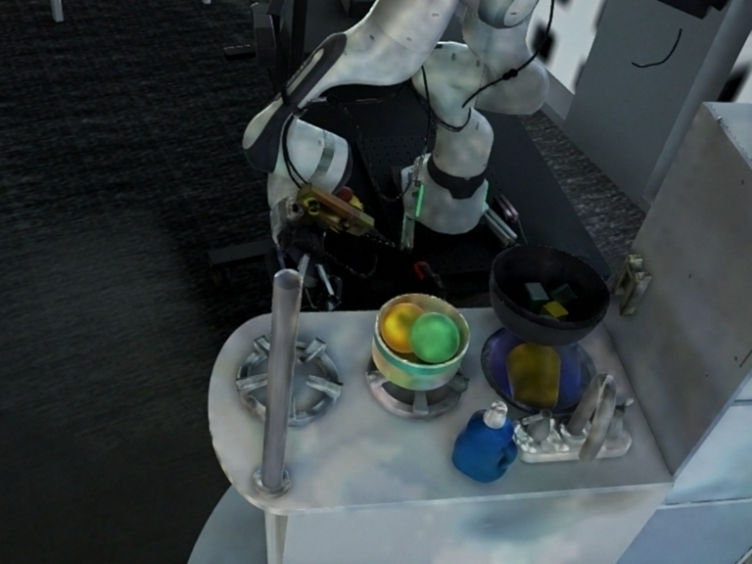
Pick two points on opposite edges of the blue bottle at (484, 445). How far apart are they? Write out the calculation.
Physical size ≈ 7.0 cm
Opposite edges: (462, 428), (510, 464)
Size in the image = √((510 - 462)² + (464 - 428)²) = 60 px
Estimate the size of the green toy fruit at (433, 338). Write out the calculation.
Physical size ≈ 6.3 cm
Opposite edges: (433, 312), (433, 363)
Size in the image = 363 - 312 = 51 px
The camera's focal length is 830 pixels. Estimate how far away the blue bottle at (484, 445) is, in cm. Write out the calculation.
Depth = focal length · physical size / size in the image = 830 · 7.0 / 60 = 96.8 cm
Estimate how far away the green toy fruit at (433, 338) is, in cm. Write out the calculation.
Depth = focal length · physical size / size in the image = 830 · 6.3 / 51 = 102.5 cm
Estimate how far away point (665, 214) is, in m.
1.072
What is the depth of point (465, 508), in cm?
102.7
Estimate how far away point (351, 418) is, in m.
1.062
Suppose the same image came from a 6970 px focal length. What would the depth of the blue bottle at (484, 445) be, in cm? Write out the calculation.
Depth = focal length · physical size / size in the image = 6970 · 7.0 / 60 = 813.2 cm
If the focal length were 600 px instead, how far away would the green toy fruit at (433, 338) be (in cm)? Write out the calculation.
Depth = focal length · physical size / size in the image = 600 · 6.3 / 51 = 74.1 cm
